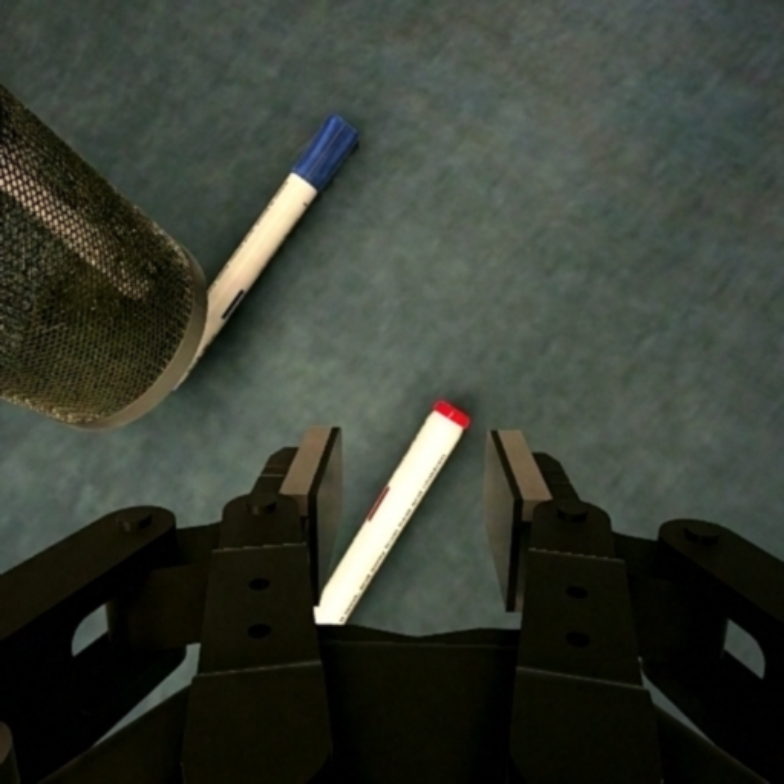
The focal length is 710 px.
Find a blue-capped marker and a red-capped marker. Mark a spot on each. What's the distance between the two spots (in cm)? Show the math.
Blue-capped marker: pixel (239, 267), depth ≈ 32.1 cm
Red-capped marker: pixel (348, 574), depth ≈ 28.6 cm
Offset in the image plane ≈ 13.9 cm
Depth offset = 32.1 - 28.6 = 3.5 cm
Total distance = √(offset in the image plane² + depth offset²) = √(13.9² + 3.5²) = 14.3 cm
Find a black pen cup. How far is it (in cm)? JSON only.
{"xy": [143, 366], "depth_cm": 24.1}
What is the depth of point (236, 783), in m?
0.054
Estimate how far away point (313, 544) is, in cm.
12.4
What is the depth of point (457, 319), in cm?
30.3
